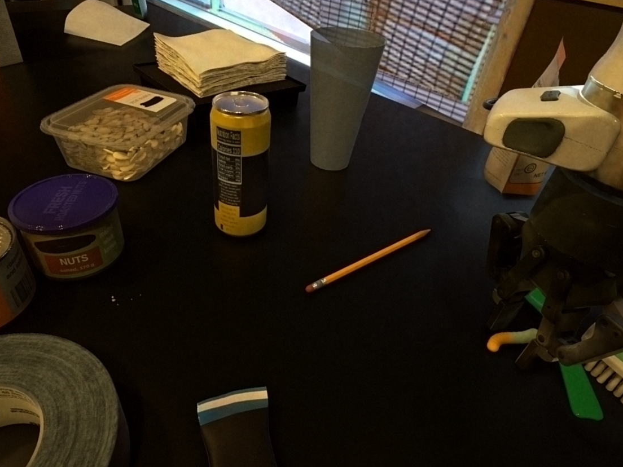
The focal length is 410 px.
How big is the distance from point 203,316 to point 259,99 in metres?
0.210

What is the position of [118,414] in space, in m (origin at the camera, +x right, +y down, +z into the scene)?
(-0.115, 0.108, 0.243)

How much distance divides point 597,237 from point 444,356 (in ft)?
0.516

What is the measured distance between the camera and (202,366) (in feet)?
1.065

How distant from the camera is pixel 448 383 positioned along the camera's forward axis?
0.340 m

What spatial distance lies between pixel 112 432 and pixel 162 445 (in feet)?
0.172

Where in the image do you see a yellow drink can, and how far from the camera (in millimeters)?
(237, 173), 393 millimeters

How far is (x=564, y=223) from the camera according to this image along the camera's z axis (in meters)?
0.269

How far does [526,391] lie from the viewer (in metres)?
0.343

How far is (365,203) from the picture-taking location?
1.731 feet

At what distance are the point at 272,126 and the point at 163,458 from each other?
20.54 inches

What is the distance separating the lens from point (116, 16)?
3.376 feet

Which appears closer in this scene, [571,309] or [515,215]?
[571,309]

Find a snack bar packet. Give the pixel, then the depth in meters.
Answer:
(244,448), 0.268 meters

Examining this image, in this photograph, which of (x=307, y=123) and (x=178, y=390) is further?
(x=307, y=123)

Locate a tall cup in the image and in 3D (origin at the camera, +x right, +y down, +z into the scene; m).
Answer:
(341, 105), at (0.036, -0.160, 0.511)

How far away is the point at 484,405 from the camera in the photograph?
1.077 feet

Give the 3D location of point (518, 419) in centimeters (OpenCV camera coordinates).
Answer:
(15.7, 14.1, 32.3)

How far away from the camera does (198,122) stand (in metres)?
0.641

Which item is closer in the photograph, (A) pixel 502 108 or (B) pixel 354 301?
(A) pixel 502 108

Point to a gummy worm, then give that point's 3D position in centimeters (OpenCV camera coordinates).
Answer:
[520, 336], at (18.4, 9.1, 37.4)
